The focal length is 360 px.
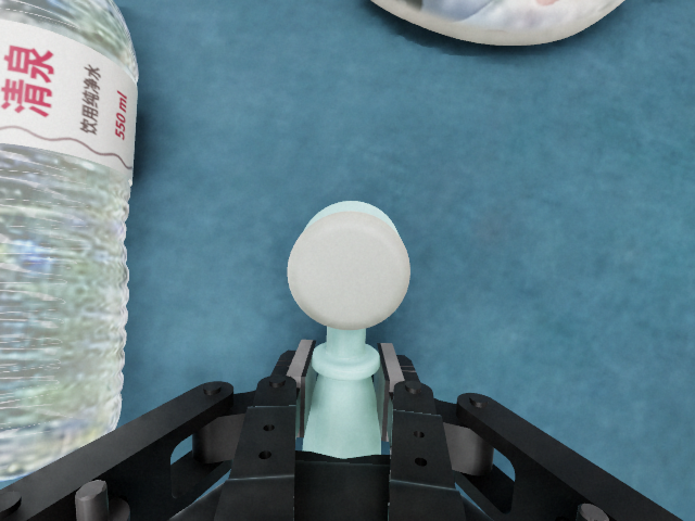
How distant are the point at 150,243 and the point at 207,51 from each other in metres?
0.105

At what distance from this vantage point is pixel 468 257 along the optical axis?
0.587 feet

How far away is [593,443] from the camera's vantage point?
172 millimetres

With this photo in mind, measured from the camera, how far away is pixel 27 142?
124mm

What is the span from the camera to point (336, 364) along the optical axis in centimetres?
12.9

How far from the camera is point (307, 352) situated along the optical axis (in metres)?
0.138

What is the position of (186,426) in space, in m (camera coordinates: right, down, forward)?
(-0.041, 0.042, 0.090)

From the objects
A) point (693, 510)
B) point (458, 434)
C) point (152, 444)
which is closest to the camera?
point (152, 444)

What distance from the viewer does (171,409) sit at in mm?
95

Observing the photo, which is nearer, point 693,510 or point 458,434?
point 458,434

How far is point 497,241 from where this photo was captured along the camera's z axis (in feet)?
0.590

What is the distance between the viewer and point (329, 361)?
13.1cm

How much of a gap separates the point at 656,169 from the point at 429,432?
0.194 meters

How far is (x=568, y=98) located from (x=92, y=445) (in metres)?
0.239

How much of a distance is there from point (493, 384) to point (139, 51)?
0.248 m

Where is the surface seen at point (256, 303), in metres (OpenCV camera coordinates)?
(-0.045, 0.021, 0.176)

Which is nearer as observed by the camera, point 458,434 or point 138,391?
point 458,434
